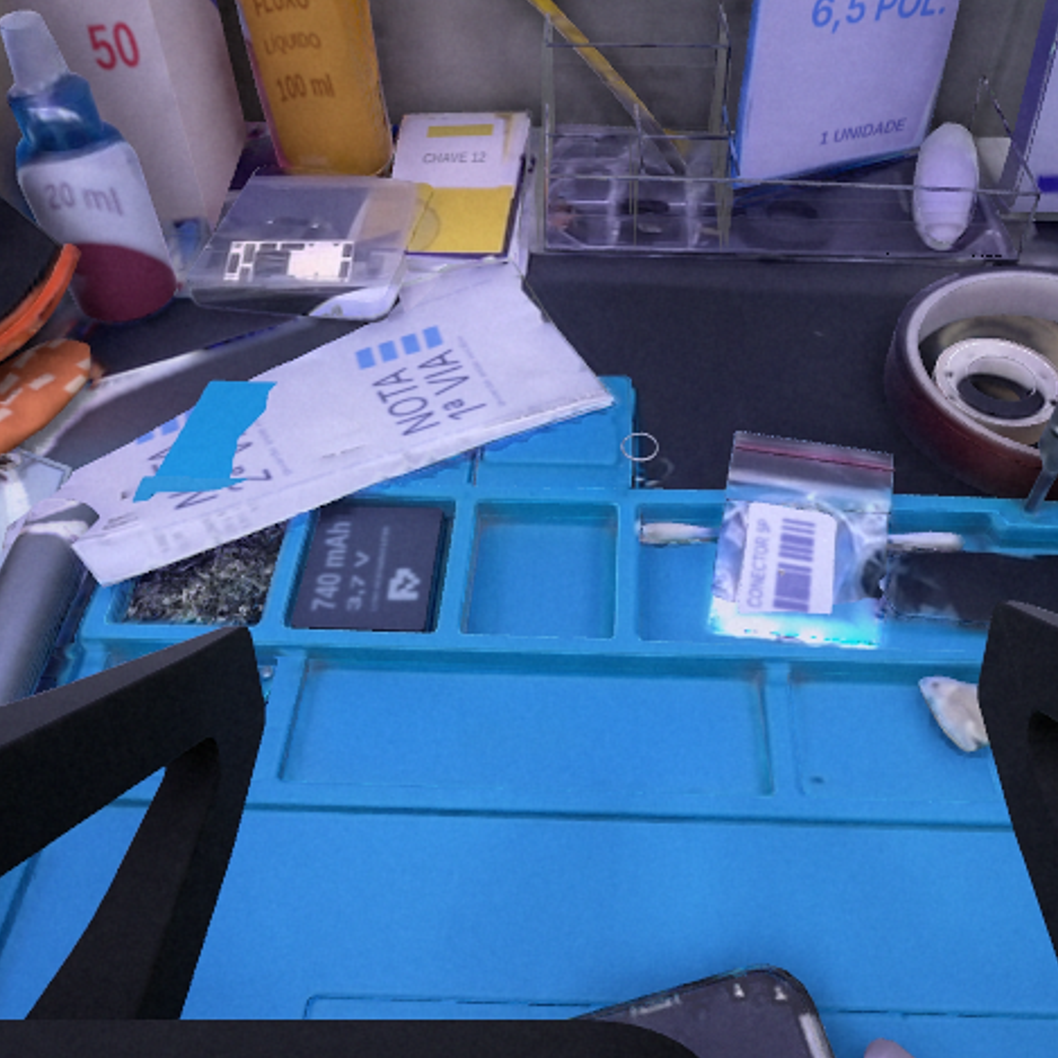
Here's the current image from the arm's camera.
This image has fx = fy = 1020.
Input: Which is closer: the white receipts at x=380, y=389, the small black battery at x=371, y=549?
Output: Comparing the white receipts at x=380, y=389 and the small black battery at x=371, y=549, the smaller distance from the camera belongs to the small black battery.
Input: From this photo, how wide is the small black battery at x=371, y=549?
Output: The small black battery at x=371, y=549 measures 3.2 centimetres across.
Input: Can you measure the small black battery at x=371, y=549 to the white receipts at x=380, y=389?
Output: Measured in 3D, the distance from the small black battery at x=371, y=549 to the white receipts at x=380, y=389 is 6.0 centimetres.
